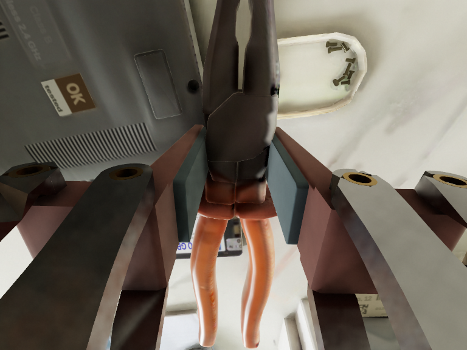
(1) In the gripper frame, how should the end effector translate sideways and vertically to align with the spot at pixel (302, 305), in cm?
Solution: 6.7 to the right; 17.4 down
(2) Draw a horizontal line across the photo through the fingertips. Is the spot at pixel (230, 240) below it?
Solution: yes
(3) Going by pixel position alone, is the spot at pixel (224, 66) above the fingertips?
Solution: yes
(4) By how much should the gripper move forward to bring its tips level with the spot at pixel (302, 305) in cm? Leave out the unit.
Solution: 3.4
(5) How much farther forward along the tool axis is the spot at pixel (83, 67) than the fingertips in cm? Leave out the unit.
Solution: 1.6
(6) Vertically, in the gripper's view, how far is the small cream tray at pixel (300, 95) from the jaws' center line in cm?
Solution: 2.1 up
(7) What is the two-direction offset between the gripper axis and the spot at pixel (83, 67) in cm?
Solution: 7.6 to the left; 3.6 up
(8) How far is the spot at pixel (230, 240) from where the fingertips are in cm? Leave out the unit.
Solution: 9.7
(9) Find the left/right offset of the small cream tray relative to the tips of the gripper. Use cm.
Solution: 4.0 to the right
